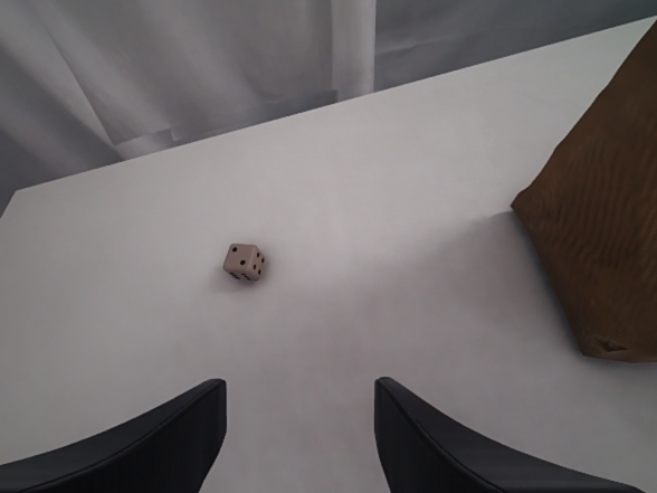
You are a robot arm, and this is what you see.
> Depth of the die seen at (239, 255) from the viewer in millimetres? Just the number.
247
> 500 mm — is the spot at (187, 205) closer than that to the camera? (yes/no)
Yes
> does the camera sit more than 600 mm from the spot at (403, 280)
(yes/no)
No
> How far off is the spot at (75, 316) from the die seen at (239, 255) in millimetres? Just the number.
204
> How far away does the spot at (354, 239) sit from the point where this was shot in millimetres? Just the number.
273
> Estimate depth: the spot at (450, 246). Answer in millimetres. Just the number.
255
